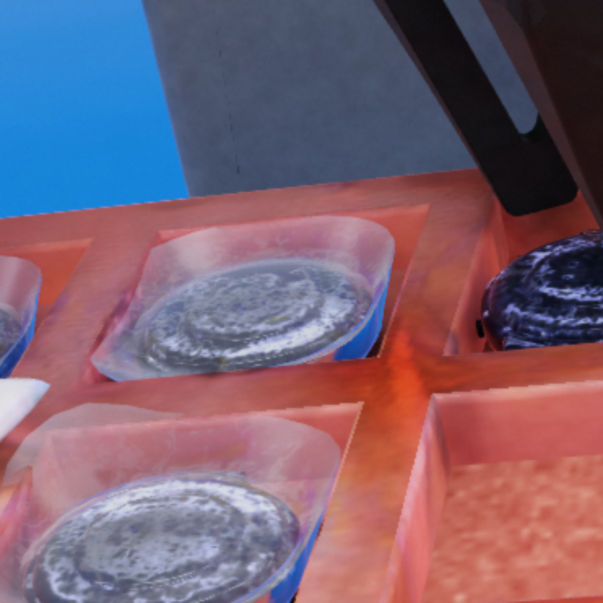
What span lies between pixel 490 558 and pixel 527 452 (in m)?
0.031

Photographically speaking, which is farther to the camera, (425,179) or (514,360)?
(425,179)

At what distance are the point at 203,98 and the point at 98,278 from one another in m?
0.220

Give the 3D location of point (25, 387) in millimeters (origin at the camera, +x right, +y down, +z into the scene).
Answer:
(-48, 15, 435)

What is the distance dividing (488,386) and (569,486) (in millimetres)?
23

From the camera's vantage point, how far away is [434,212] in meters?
0.506

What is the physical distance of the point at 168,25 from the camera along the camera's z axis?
2.334 ft

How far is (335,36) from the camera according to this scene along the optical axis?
2.315ft

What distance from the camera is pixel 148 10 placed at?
713mm

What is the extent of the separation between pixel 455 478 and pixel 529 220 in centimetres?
8.6

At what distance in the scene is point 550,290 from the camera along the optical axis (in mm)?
469

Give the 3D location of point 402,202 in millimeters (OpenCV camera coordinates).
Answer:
(21, -20, 513)

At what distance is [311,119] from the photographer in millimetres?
719

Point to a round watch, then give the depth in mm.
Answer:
(280, 265), 499 mm

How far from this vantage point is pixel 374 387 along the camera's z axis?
0.445m

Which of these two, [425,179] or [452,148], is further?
[452,148]

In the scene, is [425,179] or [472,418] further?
[425,179]

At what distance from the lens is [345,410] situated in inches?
17.40
